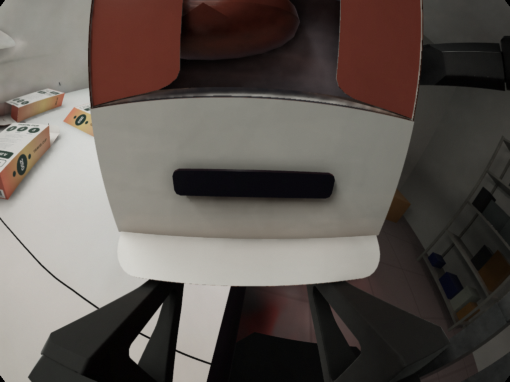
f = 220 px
fingertip plane to the spot at pixel (x=86, y=269) ... 2.7in
sideways alignment to the spot at pixel (x=232, y=63) ... left: 0.1in
vertical error from the gripper's centerline to the spot at pixel (x=232, y=63), wrist view ... up: 3.8in
the spot at pixel (x=316, y=77) up/down offset (gripper frame) ... up: 3.6in
shift to point the gripper at the spot at pixel (x=86, y=269) ... left: 7.9in, down: 3.5in
side offset from the jaws to the spot at pixel (x=316, y=77) ... right: 1.2in
